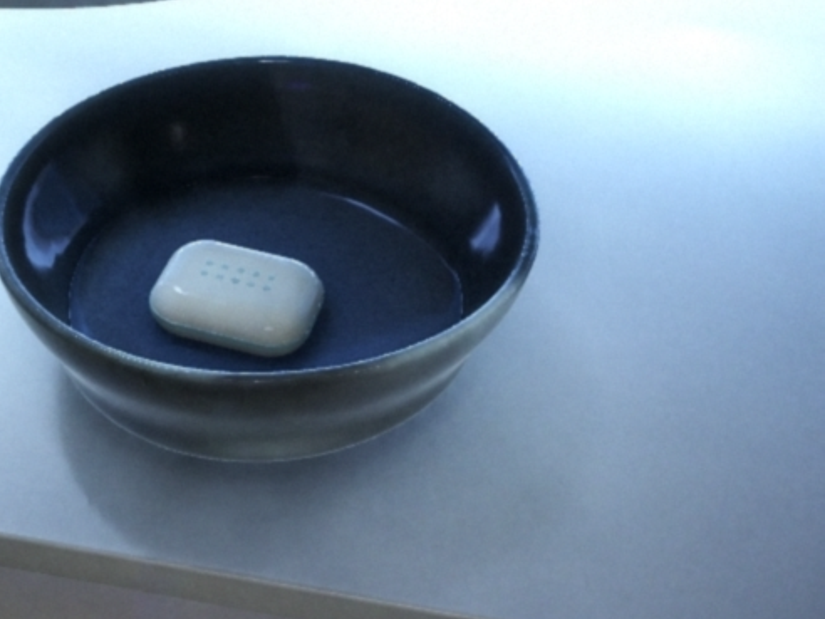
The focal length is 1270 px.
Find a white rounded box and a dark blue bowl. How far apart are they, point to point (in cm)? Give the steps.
White rounded box: at (222, 294), depth ≈ 45.9 cm
Dark blue bowl: at (327, 133), depth ≈ 51.3 cm
Gap in the image plane ≈ 7.6 cm
Depth gap = 51.3 − 45.9 = 5.4 cm
Straight-line distance = √(gap in the image plane² + depth gap²) = √(7.6² + 5.4²) = 9.3 cm
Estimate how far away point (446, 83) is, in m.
0.624
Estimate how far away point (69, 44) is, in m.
0.634
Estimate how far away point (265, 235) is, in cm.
50.7
